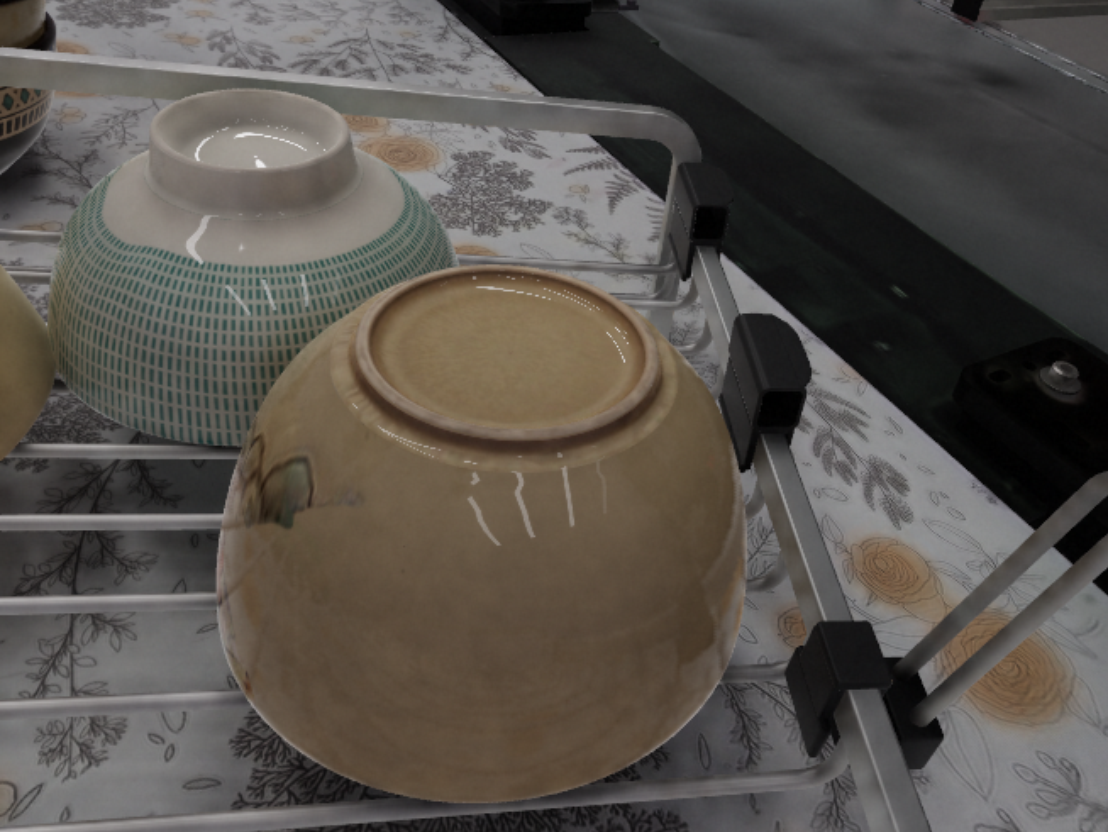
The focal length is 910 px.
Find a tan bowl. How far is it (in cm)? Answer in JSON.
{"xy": [578, 502], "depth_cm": 15.3}
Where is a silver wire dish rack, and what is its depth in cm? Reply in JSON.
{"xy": [897, 705], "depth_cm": 18.6}
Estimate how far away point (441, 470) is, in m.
0.15
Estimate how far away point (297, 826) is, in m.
0.16
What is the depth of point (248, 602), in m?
0.16
